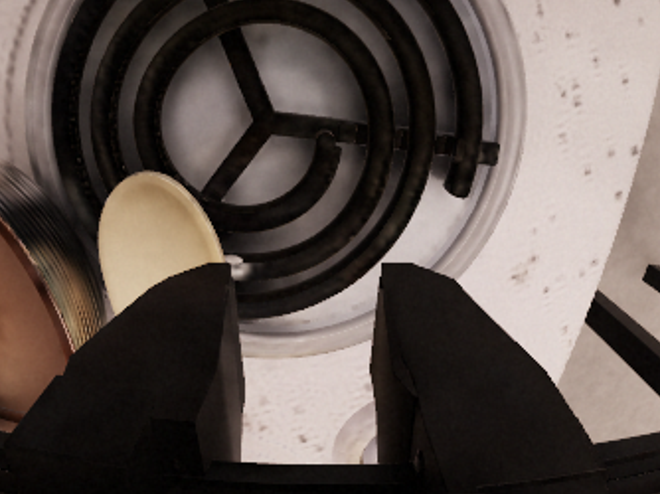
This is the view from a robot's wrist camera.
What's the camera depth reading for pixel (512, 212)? 5.8 inches.
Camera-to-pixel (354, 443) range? 6.6 inches.
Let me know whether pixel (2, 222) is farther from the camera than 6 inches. No.
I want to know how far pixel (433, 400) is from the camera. 2.0 inches.
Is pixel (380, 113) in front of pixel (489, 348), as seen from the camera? No.
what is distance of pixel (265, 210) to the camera 4.8 inches.
